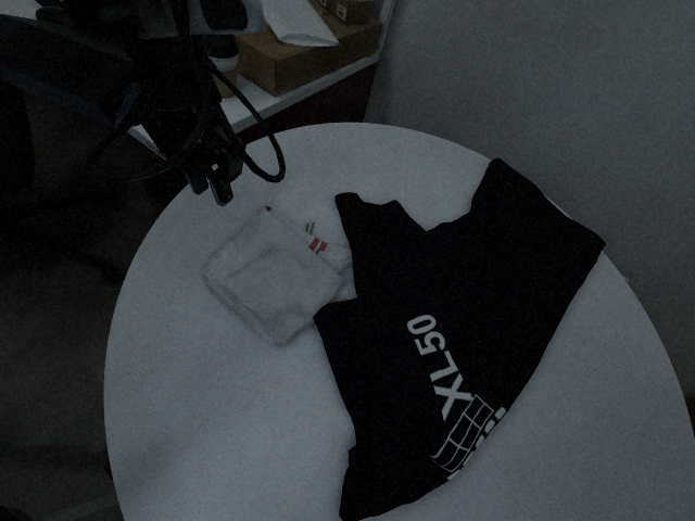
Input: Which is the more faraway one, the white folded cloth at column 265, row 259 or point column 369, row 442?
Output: white folded cloth at column 265, row 259
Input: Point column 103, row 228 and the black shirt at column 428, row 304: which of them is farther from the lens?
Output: point column 103, row 228
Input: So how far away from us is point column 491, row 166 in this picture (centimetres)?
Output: 69.5
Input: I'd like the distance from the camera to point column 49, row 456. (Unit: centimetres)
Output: 81.4
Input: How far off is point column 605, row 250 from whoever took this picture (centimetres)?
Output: 94.0
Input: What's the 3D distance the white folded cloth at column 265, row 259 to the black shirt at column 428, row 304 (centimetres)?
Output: 26.3
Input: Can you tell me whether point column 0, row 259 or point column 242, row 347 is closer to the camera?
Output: point column 242, row 347
